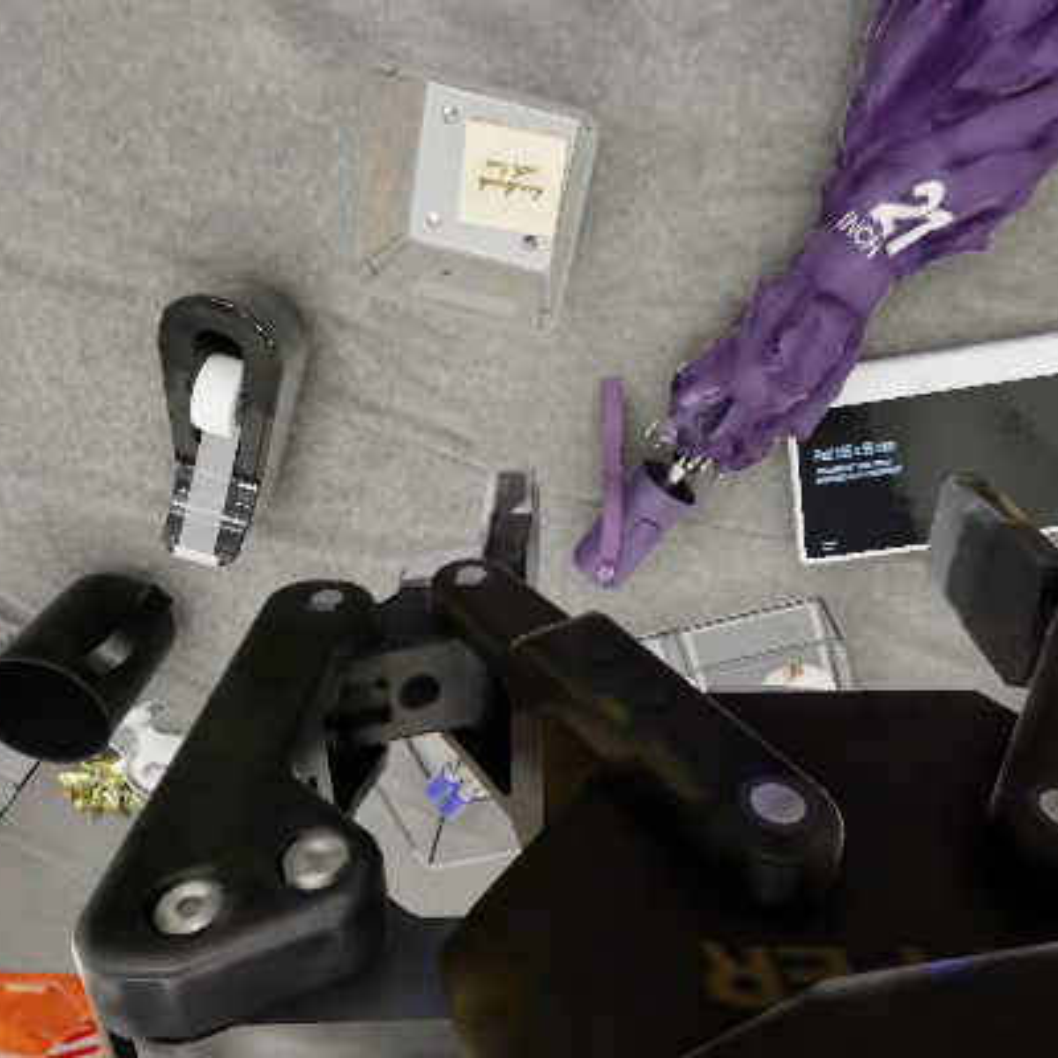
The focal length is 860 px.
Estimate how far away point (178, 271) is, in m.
0.478
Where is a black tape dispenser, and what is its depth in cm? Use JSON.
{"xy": [234, 482], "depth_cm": 49.4}
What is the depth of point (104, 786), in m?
0.678
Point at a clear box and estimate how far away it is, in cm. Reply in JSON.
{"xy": [403, 167], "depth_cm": 42.6}
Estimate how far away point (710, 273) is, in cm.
46.9
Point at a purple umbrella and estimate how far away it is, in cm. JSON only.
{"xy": [913, 154], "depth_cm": 37.1}
